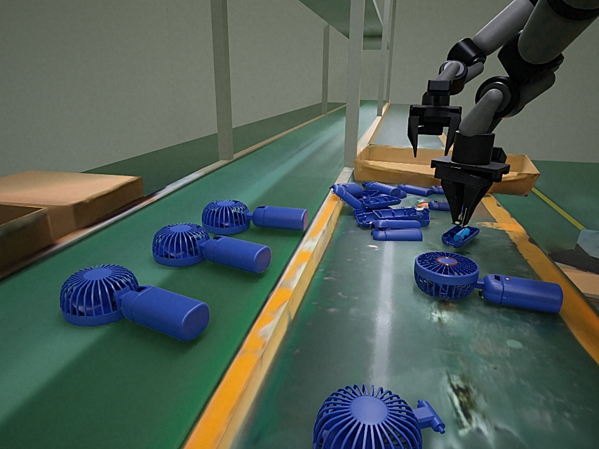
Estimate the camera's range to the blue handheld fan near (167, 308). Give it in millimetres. Around 423 mm
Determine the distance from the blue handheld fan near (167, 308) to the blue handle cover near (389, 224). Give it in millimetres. Around 488 mm
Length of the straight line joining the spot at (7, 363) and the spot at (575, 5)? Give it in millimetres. Around 641 mm
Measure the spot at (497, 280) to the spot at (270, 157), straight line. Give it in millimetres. Around 953 mm
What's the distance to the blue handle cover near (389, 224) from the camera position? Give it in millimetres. Around 798 mm
